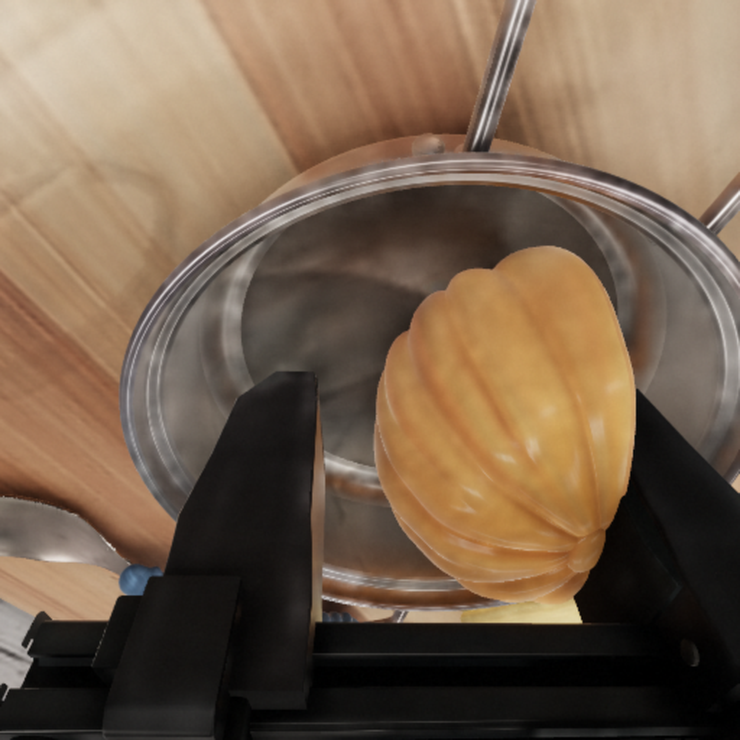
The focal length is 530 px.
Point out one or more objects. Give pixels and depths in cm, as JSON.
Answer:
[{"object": "orange food", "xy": [518, 341], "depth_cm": 6.6}]

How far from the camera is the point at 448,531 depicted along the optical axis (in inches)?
2.98

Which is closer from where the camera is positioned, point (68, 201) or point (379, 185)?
point (379, 185)

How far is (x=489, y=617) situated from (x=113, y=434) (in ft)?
0.38

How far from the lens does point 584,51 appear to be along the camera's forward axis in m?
0.07

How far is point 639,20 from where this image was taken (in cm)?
7.2

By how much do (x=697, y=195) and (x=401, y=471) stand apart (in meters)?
0.07

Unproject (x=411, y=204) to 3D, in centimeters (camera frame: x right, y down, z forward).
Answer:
(0.7, -2.7, 8.7)

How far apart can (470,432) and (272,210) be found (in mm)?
36

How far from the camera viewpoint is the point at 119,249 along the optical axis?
95 mm

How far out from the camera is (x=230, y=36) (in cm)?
7.4

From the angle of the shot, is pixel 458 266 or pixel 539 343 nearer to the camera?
pixel 539 343

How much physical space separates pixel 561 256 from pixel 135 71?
0.07 metres

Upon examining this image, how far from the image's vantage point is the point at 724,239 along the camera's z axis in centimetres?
9.2

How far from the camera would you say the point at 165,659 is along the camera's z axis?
50mm

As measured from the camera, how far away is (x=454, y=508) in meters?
0.07

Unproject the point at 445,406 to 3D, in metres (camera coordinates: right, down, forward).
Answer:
(0.010, 0.005, 0.071)
